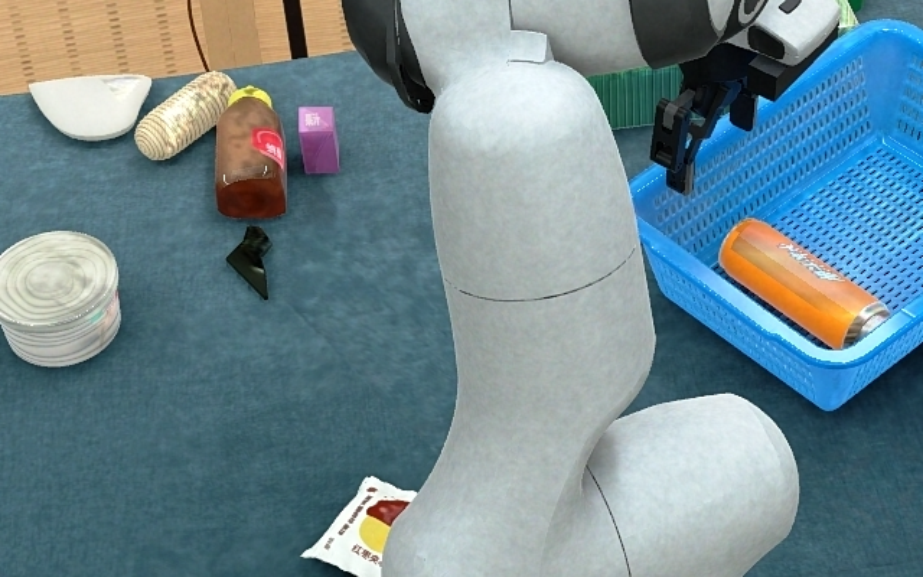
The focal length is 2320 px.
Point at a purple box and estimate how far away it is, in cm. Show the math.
Location: (318, 126)
Opposite edges: (318, 106), (318, 172)
Apparent span = 172 - 106 = 66 px
Real span ≈ 6.1 cm
Depth = focal length * real span / apparent span = 2320 * 6.1 / 66 = 214.4 cm
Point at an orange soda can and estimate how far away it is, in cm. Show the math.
Location: (853, 310)
Opposite edges: (782, 312), (819, 259)
Apparent span = sqrt((819 - 782)^2 + (312 - 259)^2) = 65 px
Real span ≈ 5.3 cm
Depth = focal length * real span / apparent span = 2320 * 5.3 / 65 = 189.2 cm
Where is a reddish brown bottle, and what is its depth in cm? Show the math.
Location: (261, 134)
Opposite edges: (216, 157), (285, 157)
Apparent span = 285 - 216 = 69 px
Real span ≈ 6.2 cm
Depth = focal length * real span / apparent span = 2320 * 6.2 / 69 = 208.5 cm
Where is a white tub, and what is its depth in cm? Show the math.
Location: (29, 346)
Opposite edges: (13, 349), (120, 320)
Apparent span = sqrt((120 - 13)^2 + (349 - 320)^2) = 111 px
Real span ≈ 9.4 cm
Depth = focal length * real span / apparent span = 2320 * 9.4 / 111 = 196.5 cm
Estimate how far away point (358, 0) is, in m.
1.253
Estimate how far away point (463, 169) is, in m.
1.199
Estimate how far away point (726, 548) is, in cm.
133.5
